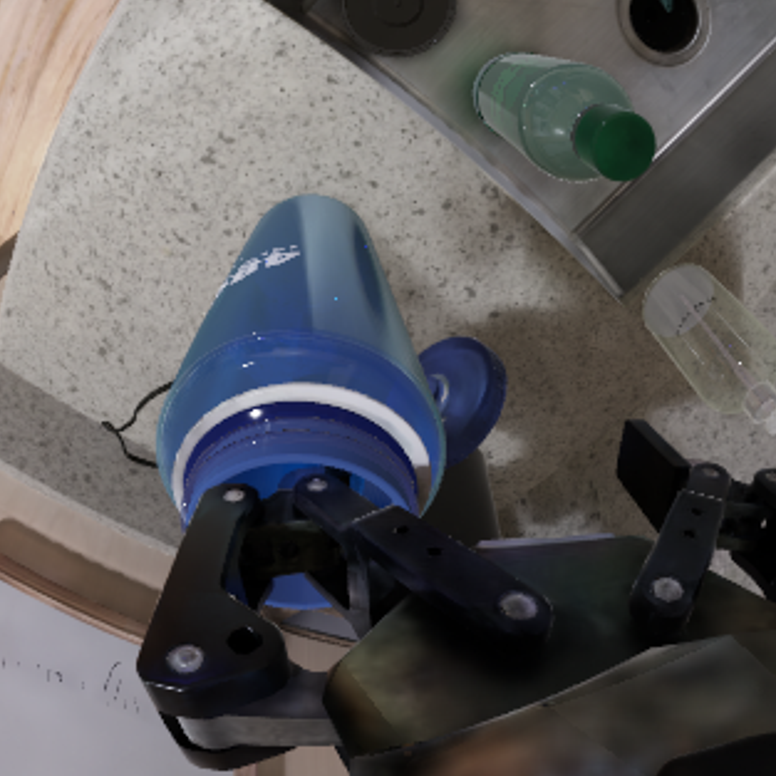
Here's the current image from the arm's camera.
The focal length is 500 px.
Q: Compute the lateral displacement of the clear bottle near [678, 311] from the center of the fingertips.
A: Relative to the jaws, the side-to-side position of the clear bottle near [678, 311] is 19.3 centimetres to the right.
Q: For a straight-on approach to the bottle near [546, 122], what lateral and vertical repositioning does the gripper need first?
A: Along its own axes, the gripper should go toward the bottle near [546, 122] by 5.7 centimetres to the right and 13.5 centimetres up.
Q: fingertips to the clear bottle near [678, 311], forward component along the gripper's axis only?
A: In the pointing direction, the distance still to close between the jaws and the clear bottle near [678, 311] is 20.6 centimetres.
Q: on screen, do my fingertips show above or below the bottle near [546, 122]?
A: In the picture, the fingertips are below the bottle near [546, 122].
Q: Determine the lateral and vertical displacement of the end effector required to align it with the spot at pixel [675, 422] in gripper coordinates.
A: To line the gripper up with the spot at pixel [675, 422] in its own frame, it should move 24.5 centimetres to the right and 12.0 centimetres down.
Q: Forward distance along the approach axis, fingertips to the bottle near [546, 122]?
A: Only counting the approach direction, the bottle near [546, 122] is forward of the fingertip plane by 14.8 centimetres.
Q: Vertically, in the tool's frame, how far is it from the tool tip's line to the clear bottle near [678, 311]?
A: In the wrist camera image, the vertical offset of the clear bottle near [678, 311] from the gripper's pointing line is 0.6 centimetres up.
